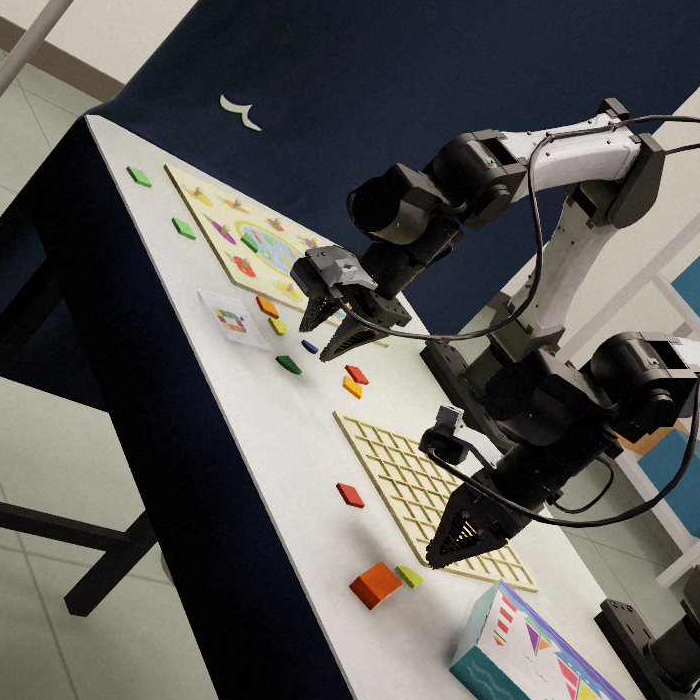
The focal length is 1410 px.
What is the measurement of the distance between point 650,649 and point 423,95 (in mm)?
808

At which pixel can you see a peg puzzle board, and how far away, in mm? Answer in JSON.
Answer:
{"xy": [279, 256], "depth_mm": 1795}

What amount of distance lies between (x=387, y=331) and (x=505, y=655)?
34.8 cm

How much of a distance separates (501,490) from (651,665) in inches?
16.04

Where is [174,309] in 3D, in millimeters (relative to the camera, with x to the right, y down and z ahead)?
(-181, -42, 1457)

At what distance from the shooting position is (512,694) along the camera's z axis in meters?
1.267

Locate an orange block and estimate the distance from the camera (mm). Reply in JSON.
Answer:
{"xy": [375, 593], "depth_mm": 1254}

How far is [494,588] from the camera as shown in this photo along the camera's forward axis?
141.1 cm

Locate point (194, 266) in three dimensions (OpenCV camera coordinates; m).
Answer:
(-0.174, -0.093, 1.579)

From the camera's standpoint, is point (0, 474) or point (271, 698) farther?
point (0, 474)

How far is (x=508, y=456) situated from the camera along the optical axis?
1.300 meters

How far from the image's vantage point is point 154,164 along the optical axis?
173.8cm

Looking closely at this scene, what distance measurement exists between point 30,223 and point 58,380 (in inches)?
11.68

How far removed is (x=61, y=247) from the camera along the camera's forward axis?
1.638m

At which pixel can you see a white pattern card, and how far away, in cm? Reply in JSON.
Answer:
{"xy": [226, 315], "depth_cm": 153.6}

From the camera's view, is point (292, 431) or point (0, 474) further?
point (0, 474)

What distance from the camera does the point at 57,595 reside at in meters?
2.251

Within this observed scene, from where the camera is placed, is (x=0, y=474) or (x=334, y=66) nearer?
(x=334, y=66)

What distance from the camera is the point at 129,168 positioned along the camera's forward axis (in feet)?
5.422

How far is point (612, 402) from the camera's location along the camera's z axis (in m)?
1.267

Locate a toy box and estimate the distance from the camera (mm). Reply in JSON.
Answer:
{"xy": [527, 660], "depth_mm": 1321}
